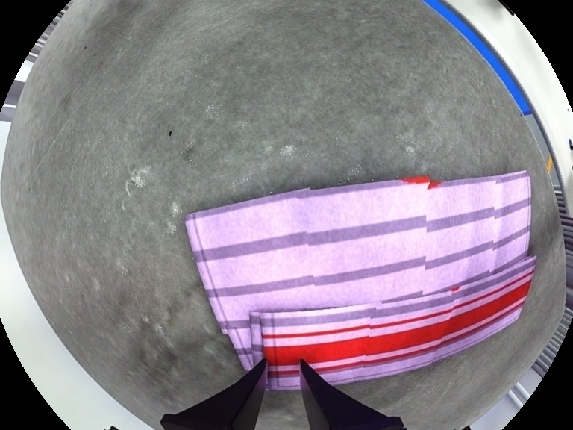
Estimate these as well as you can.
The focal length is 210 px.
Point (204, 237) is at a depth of 0.118 metres.
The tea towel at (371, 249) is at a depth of 0.113 metres.
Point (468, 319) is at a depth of 0.113 metres.
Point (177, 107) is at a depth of 0.122 metres.
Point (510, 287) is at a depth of 0.106 metres.
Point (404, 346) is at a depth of 0.119 metres.
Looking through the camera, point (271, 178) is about 0.125 metres away.
